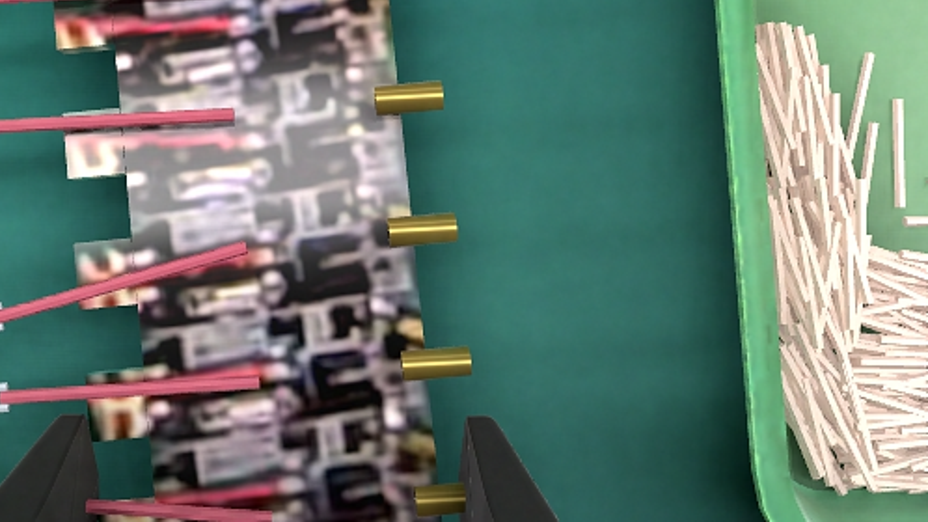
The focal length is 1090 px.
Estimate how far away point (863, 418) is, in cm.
14.7
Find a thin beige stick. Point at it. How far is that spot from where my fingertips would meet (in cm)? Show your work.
Where the fingertips would meet: at (277, 446), depth ≈ 13.1 cm
Thin beige stick: at (897, 138), depth ≈ 15.1 cm
Forward = object depth - fingertip depth = 15.1 - 13.1 = 2.0 cm
Right of the fingertips ≈ 8.5 cm
Down from the fingertips ≈ -3.8 cm
Distance = √(forward² + right² + down²) = √(2.0² + 8.5² + (-3.8)²) = 9.5 cm
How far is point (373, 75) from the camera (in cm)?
13.3
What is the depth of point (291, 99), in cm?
13.3
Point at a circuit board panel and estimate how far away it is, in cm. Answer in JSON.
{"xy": [278, 200], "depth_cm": 13.2}
